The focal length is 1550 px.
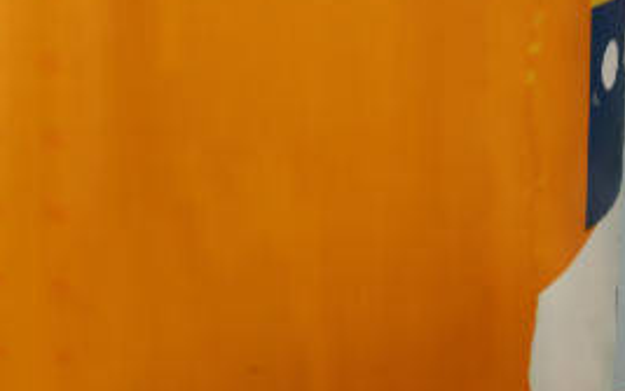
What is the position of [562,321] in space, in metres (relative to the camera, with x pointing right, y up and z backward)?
(0.017, -0.009, -0.107)

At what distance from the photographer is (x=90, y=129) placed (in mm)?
94

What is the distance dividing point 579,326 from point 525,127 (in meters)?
0.017

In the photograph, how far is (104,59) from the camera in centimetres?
9.3

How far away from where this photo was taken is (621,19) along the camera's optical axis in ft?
0.361

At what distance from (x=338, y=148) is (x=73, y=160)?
1.6 cm

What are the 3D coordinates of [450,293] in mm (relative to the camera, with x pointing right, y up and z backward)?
(9, -6, -101)

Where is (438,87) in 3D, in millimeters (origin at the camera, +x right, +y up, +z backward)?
(8, 7, -97)

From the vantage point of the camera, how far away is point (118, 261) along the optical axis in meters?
0.096

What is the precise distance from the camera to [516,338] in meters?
0.105

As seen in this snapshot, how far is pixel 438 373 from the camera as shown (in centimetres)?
10.2

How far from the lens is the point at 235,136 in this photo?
95 mm

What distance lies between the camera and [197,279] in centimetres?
9.7

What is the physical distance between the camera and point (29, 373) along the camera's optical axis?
0.326 ft
